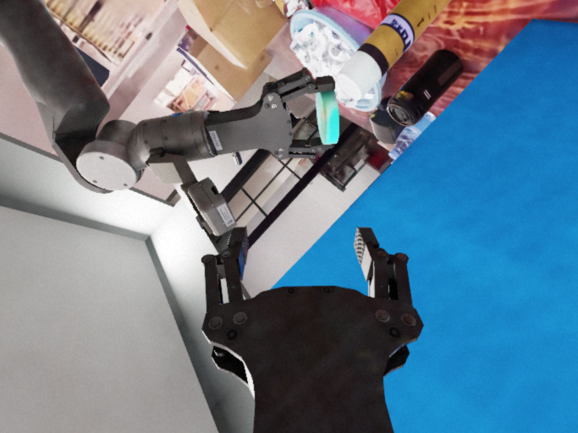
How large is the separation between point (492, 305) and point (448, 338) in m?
0.07

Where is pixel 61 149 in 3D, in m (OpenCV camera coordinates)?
(-0.268, -0.079, 0.301)

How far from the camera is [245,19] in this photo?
2.838ft

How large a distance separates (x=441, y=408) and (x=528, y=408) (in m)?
0.08

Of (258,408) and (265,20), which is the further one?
(265,20)

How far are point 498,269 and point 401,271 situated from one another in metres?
0.27

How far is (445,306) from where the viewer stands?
0.33 m

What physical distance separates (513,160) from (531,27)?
0.750ft

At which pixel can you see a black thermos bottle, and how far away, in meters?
(439, 82), 0.563 meters

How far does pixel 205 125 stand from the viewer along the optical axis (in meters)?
0.29

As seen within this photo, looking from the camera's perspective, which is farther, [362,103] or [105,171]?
[362,103]

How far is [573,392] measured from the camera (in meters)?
0.26

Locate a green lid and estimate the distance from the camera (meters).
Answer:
[324,115], 0.280 meters

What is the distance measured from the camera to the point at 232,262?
5.45 inches

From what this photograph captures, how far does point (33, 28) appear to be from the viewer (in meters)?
0.26

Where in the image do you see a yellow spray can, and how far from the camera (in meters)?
(385, 41), 0.434 meters

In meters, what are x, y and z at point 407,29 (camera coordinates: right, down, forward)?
(0.196, -0.313, 0.433)

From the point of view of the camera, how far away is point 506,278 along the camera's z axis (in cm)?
31.2

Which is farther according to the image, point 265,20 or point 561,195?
point 265,20

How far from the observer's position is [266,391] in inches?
3.43
